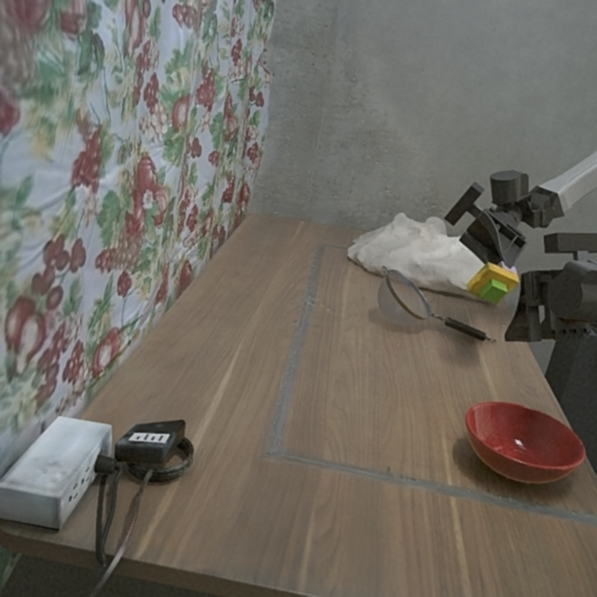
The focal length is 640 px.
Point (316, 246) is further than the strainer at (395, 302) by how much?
0.51 m
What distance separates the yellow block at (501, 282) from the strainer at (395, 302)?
0.22 m
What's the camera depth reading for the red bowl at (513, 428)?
0.95 m
